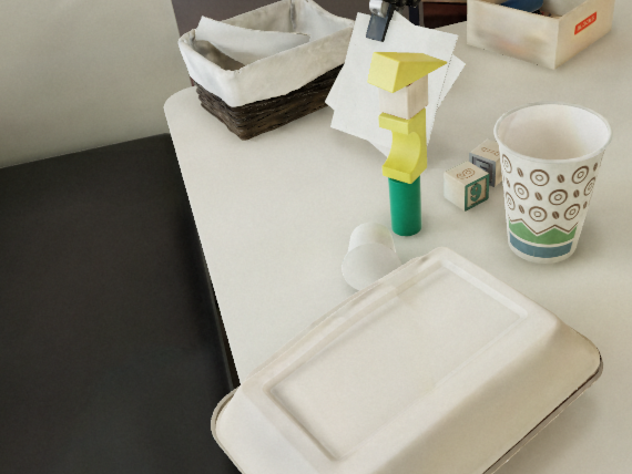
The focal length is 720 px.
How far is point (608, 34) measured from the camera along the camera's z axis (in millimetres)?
920

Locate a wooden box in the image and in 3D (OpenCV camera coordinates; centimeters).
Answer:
(529, 34), at (25.8, -24.4, 86.5)

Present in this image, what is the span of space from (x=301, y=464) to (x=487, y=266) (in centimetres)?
28.3

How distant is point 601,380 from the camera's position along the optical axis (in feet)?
1.673

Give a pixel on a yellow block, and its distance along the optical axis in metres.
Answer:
[411,151], 0.616 metres

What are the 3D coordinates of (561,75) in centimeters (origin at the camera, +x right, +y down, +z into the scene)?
(29.2, -19.2, 85.2)

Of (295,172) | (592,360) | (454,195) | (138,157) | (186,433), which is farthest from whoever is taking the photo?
(138,157)

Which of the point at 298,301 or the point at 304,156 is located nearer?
the point at 298,301

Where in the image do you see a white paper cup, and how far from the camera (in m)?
[542,207], 0.564 m

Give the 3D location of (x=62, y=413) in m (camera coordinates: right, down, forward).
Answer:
(-0.303, 0.211, 0.872)

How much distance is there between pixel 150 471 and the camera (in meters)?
0.798

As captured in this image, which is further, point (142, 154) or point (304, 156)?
point (142, 154)

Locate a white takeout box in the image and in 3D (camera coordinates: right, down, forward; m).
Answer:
(441,411), at (0.072, 0.099, 0.411)

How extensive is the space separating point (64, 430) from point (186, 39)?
1.574ft

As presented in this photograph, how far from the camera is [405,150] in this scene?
0.619 m

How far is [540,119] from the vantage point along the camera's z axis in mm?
598

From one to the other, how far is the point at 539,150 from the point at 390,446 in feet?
1.063

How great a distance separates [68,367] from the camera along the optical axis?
930mm

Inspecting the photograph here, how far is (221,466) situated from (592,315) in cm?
43.9

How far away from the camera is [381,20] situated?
2.366 ft

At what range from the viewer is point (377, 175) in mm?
738
